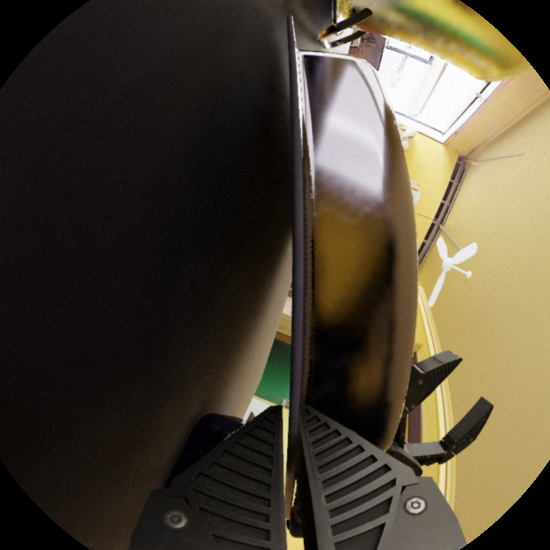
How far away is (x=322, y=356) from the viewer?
0.072m

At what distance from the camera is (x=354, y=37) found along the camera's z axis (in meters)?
0.142

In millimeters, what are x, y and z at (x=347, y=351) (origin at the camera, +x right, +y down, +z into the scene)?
(25, 26, 72)

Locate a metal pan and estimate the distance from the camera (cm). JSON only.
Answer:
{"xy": [345, 327], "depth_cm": 7.2}

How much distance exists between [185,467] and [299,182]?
0.811 feet

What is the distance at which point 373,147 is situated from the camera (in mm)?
72

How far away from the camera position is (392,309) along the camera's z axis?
0.233 ft

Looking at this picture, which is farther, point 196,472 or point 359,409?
point 359,409

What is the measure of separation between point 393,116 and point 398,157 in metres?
0.025

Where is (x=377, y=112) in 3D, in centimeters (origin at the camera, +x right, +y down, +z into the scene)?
(4.3, -6.8, 7.3)

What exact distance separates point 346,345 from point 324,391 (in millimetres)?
18

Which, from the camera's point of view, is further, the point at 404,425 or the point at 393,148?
the point at 404,425

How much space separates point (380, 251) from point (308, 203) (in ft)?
0.096

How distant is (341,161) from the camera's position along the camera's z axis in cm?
7.3

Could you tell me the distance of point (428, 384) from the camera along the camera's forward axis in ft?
0.553

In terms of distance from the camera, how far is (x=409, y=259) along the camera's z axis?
0.238ft

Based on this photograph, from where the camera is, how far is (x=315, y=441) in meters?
0.051

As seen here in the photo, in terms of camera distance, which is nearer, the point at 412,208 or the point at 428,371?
the point at 412,208
